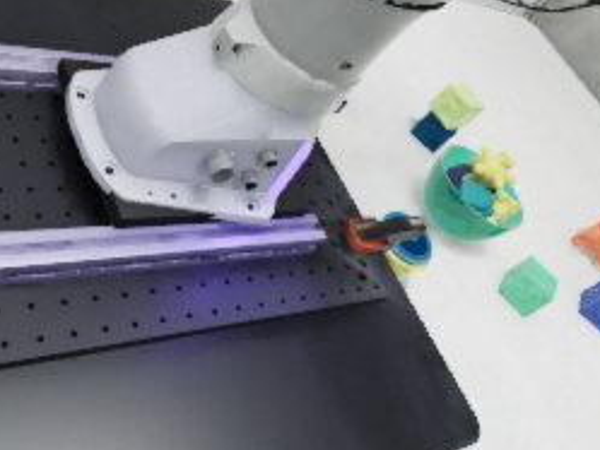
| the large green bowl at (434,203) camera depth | 105 cm |
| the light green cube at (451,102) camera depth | 117 cm |
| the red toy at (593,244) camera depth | 130 cm |
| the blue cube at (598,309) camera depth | 117 cm |
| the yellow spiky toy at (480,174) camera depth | 103 cm |
